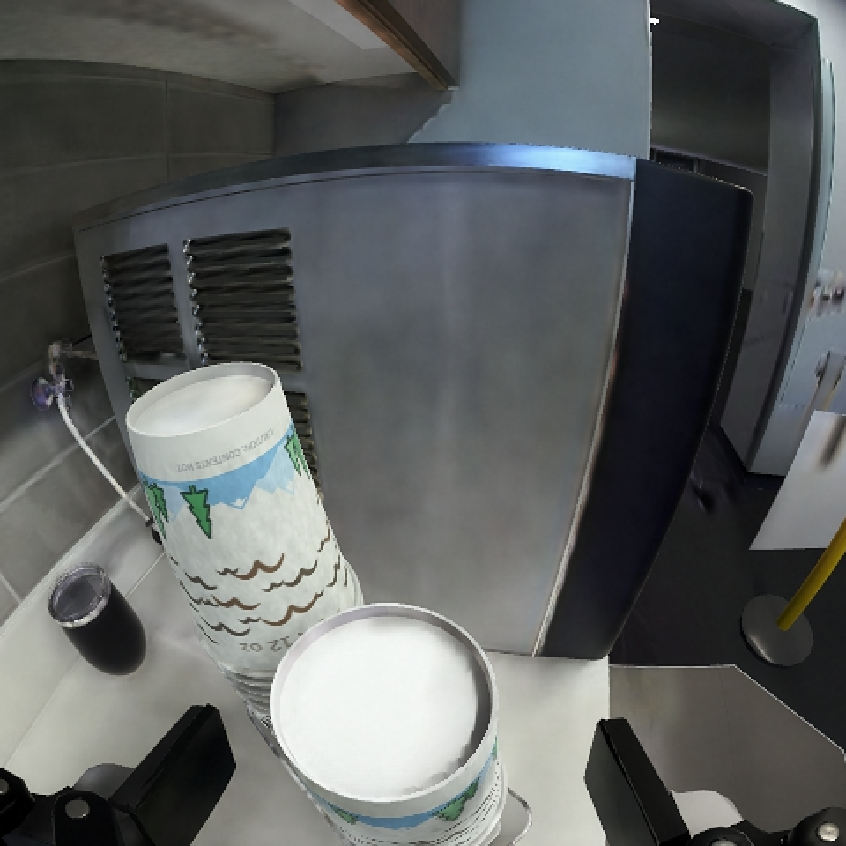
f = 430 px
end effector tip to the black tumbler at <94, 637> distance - 41.0cm.
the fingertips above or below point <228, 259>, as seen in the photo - Below.
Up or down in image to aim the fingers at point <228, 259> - Up.
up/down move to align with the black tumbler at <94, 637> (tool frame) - Down 13.8cm.
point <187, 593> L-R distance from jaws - Left 9.3cm.
